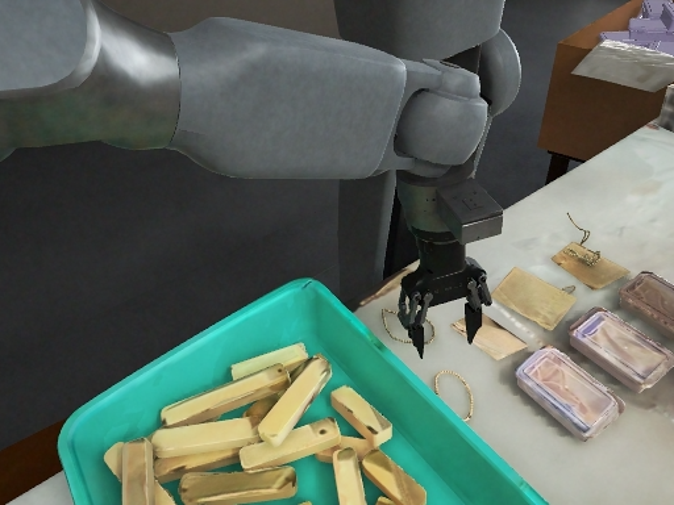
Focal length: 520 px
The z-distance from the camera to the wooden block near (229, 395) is 61.7 centimeters.
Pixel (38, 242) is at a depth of 201.6 centimeters.
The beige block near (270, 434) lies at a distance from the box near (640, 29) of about 125.9 centimeters.
